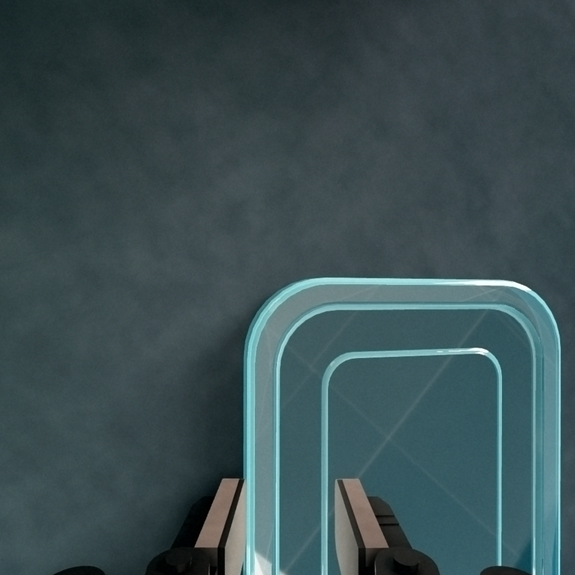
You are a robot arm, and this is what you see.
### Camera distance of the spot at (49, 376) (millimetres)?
It's roughly 120 millimetres from the lens.

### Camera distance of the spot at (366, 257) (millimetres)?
It's roughly 144 millimetres from the lens.

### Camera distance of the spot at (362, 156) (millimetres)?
It's roughly 145 millimetres from the lens.

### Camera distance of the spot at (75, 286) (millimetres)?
It's roughly 122 millimetres from the lens.

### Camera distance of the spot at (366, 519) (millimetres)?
It's roughly 98 millimetres from the lens.

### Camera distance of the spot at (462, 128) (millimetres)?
It's roughly 155 millimetres from the lens.

